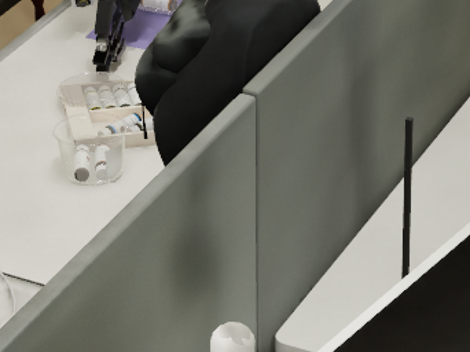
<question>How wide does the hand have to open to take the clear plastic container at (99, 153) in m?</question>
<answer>0.10 m.</answer>
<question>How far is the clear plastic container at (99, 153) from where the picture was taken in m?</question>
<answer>3.16 m.</answer>
